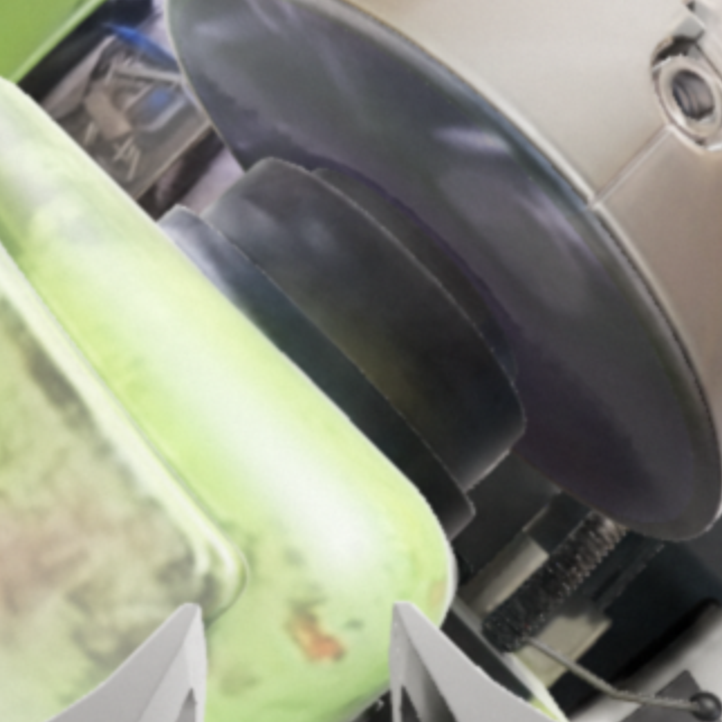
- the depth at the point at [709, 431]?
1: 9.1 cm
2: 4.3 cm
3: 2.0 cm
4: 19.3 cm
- 4
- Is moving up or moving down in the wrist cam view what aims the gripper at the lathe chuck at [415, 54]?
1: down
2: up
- 2
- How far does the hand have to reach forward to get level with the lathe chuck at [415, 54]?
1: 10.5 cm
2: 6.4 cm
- 1
